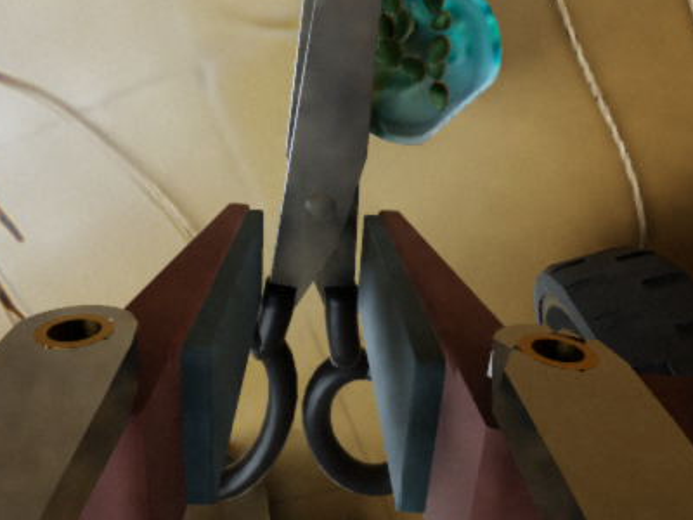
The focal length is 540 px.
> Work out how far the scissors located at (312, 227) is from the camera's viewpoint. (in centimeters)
10.4
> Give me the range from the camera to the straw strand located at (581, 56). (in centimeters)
29.1
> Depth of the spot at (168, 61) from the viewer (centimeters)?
29.3
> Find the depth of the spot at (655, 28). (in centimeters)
29.0
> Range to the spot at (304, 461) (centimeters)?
41.3
